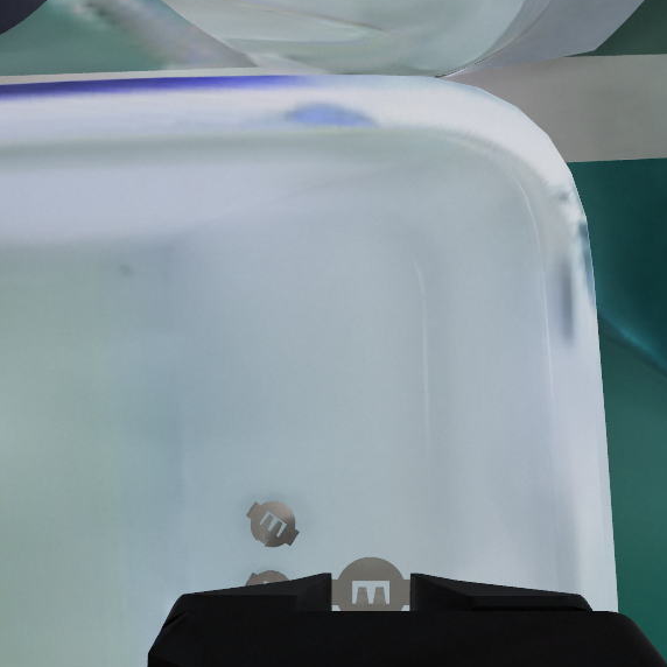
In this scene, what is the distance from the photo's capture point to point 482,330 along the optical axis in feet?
0.779

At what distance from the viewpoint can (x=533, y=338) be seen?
20.2cm

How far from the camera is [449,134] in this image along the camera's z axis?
19.3 cm

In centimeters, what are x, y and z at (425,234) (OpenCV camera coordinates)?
(3.6, -3.8, 27.5)

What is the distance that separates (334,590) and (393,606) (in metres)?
0.015

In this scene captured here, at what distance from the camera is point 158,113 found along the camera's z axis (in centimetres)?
19.5

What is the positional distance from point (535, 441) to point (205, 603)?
12.7 centimetres

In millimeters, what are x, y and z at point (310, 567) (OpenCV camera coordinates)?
(-9, 96, 299)

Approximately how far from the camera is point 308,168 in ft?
0.720

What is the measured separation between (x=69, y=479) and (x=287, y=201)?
149 mm

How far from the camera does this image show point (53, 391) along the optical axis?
0.298 meters

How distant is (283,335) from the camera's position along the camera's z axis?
29.2cm

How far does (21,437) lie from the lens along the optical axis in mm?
300

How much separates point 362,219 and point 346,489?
0.110 metres

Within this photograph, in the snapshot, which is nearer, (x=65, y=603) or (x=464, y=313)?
(x=464, y=313)

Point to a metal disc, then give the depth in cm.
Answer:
[365, 570], 18.1 cm

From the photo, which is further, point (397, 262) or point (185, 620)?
point (397, 262)

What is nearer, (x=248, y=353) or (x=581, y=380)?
(x=581, y=380)
